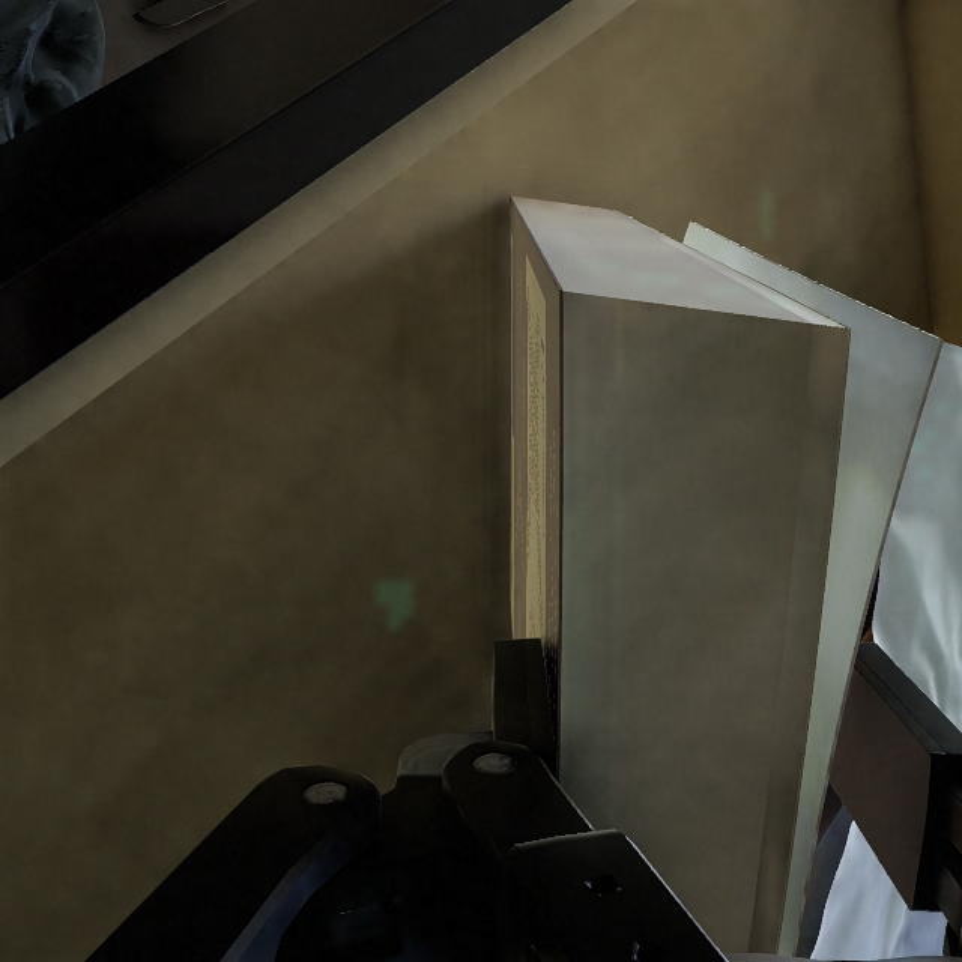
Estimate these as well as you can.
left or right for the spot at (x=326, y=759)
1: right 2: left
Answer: 2
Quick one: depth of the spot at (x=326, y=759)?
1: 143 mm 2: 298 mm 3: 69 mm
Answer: 2
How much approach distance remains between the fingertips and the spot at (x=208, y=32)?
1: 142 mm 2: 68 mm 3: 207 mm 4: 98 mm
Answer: 4
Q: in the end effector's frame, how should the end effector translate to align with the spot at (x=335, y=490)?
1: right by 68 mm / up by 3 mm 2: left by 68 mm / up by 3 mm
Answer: 2
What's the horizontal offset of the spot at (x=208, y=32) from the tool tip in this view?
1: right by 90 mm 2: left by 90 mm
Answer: 2
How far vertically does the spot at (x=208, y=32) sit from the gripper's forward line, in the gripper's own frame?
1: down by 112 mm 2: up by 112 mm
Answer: 2
